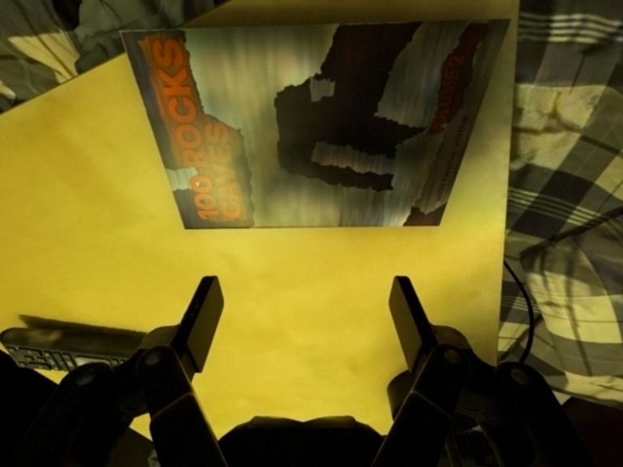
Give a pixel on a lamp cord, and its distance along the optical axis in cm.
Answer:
(528, 344), 29.8 cm

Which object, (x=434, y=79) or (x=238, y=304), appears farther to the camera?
(x=238, y=304)

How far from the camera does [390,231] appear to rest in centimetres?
20.8

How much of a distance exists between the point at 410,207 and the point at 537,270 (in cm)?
73.4

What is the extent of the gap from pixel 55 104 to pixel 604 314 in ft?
3.328

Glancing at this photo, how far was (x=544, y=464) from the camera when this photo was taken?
6.7cm

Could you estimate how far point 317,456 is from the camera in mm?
68

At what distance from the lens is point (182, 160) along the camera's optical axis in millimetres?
150

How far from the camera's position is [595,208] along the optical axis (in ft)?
2.085

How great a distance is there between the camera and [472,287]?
239 mm

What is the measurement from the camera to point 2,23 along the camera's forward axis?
1.521ft

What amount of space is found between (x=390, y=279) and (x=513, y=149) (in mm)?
511

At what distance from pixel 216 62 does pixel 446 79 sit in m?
0.109

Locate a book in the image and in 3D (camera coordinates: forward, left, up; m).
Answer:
[323, 163], at (0.149, -0.007, 0.040)

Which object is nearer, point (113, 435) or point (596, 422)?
point (113, 435)

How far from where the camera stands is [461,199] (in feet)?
0.627

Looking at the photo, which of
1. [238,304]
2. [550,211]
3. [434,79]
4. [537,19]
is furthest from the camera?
[550,211]

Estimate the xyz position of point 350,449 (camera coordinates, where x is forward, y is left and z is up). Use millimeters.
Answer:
(69, -10, -57)

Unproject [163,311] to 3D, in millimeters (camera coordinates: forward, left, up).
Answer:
(268, 150, -80)
